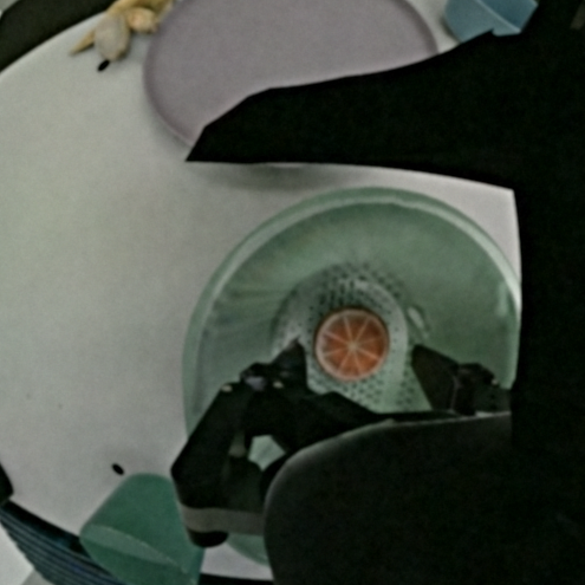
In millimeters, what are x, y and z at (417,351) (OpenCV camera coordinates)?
(79, 37, 170)

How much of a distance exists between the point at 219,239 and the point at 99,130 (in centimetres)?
17.3

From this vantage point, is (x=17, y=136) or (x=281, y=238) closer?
(x=281, y=238)

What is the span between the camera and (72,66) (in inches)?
7.88

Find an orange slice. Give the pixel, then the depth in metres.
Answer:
(345, 355), 0.201 metres

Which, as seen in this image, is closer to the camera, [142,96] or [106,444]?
[142,96]

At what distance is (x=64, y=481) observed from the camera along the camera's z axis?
0.255m

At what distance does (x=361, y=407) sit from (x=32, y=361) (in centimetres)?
35.7

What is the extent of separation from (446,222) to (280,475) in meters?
0.126

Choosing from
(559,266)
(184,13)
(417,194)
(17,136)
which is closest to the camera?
(559,266)

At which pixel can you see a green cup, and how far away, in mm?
[164,570], 190 mm

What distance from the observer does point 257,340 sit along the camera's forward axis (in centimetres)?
18.8

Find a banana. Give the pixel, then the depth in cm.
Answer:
(111, 38), 16.9 cm

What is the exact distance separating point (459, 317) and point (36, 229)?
38.8cm

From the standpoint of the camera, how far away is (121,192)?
216 mm

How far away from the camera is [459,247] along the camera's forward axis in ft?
0.412

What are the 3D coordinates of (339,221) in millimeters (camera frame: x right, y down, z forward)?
(21, -31, 125)

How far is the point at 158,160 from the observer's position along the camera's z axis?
0.698ft

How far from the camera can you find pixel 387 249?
16.7 cm

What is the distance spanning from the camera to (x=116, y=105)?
0.207 metres
